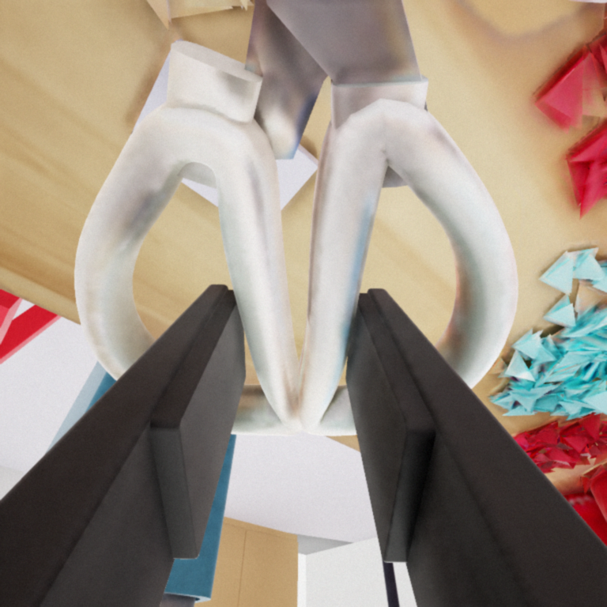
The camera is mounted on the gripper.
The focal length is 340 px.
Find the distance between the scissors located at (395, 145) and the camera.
1.7 inches
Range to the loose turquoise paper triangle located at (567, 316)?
7.8 inches
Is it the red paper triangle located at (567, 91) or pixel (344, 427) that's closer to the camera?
pixel (344, 427)
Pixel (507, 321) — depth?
2.6 inches
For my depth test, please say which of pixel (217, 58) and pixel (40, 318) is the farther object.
pixel (40, 318)
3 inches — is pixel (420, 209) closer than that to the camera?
no
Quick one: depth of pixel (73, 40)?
4.6 inches
